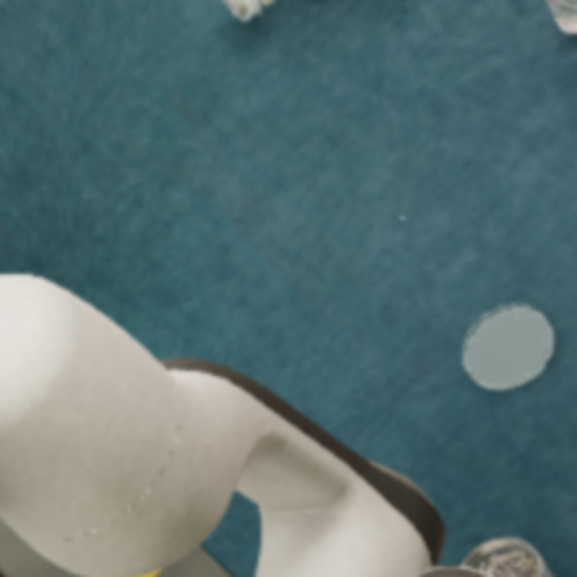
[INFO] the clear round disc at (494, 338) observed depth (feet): 8.6
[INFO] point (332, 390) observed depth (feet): 8.7
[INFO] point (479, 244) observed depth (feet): 8.8
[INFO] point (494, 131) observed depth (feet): 8.9
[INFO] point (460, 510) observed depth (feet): 8.4
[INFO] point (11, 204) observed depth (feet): 9.4
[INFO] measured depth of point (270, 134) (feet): 9.2
